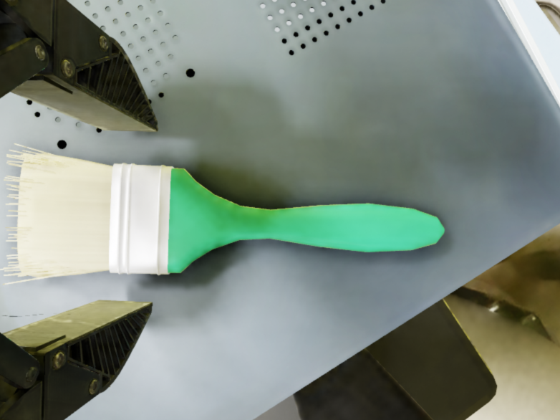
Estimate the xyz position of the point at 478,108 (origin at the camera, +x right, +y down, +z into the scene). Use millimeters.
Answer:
(107, -54, 220)

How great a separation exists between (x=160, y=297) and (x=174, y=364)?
0.035 meters

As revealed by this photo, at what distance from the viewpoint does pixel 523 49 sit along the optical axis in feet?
0.731

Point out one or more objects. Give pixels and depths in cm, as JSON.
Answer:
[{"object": "paint brush", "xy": [150, 238], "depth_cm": 19.0}]

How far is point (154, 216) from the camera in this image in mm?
191

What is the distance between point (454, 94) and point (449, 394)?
2.661 feet

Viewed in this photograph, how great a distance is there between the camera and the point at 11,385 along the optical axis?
0.354ft

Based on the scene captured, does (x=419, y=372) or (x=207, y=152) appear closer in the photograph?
(x=207, y=152)

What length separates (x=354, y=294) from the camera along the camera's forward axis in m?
0.211

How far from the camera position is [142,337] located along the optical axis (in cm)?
20.2

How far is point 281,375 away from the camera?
207mm

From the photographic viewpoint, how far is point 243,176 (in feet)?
0.683

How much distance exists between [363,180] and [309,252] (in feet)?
0.156

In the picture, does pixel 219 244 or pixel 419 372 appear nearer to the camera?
pixel 219 244

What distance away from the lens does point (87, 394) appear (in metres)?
0.134

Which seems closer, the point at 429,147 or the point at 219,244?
the point at 219,244

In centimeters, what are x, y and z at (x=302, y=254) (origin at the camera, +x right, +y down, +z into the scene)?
(1.2, 2.3, 21.0)

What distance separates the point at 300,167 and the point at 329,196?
0.021 m
